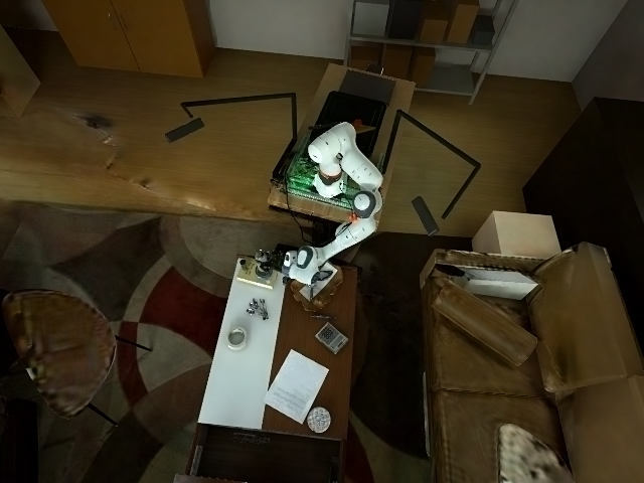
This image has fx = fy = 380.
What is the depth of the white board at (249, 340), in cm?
186.3
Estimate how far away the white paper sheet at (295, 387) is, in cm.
174.2
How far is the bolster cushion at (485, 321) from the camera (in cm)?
183.5
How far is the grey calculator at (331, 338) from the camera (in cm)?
195.6
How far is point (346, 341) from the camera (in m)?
1.949
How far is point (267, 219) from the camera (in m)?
2.838
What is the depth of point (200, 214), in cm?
284.0
